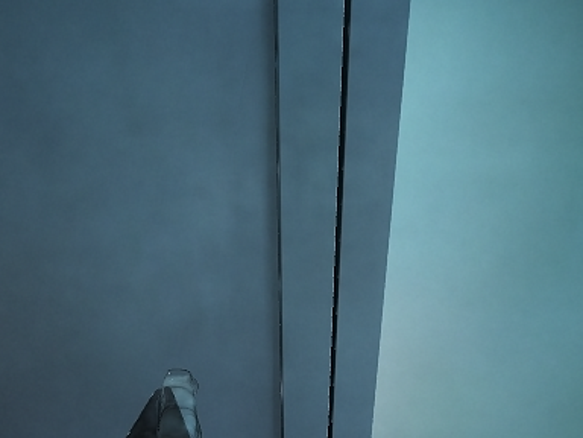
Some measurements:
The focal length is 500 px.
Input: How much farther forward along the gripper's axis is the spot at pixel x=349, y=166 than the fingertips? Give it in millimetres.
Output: The spot at pixel x=349, y=166 is 137 millimetres ahead.
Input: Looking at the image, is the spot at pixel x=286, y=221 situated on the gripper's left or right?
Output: Going by the photo, right.
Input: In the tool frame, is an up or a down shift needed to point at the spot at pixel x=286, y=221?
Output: Shift down.
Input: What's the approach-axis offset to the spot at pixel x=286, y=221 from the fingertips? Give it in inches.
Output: I'd say 5.4 inches.
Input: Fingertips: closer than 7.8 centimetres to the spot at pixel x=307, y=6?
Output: No.
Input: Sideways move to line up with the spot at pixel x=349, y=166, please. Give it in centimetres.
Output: 7.7 centimetres right, more or less.
